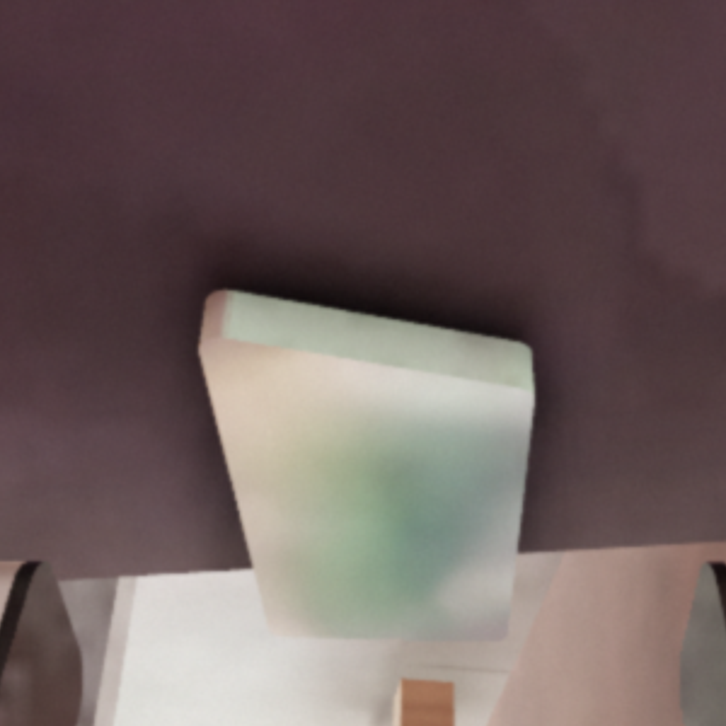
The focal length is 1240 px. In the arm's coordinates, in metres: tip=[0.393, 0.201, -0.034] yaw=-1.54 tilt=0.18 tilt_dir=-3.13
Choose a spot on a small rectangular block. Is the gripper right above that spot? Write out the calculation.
Small rectangular block: at (332, 487)
Going straight down, the gripper lands at: (382, 508)
Offset right in the image ≈ -0.005 m
Offset up in the image ≈ 0.004 m
Image right, in the arm's axes = (cos(yaw), sin(yaw)) = (cos(-1.54), sin(-1.54)) = (0.031, -1.000)
Image up, in the arm's axes = (-sin(yaw), cos(yaw)) = (1.000, 0.031)
Move = offset right × image right + offset up × image up = -0.005 × (0.031, -1.000) + 0.004 × (1.000, 0.031) = (0.004, 0.005) m
Target = tip + move = (0.393, 0.201) + (0.004, 0.005) = (0.397, 0.206) m
Distance to move = √(0.004² + 0.005²) = 0.006 m
Lined up (within 0.02 m)? 0.006 < 0.02, so yes
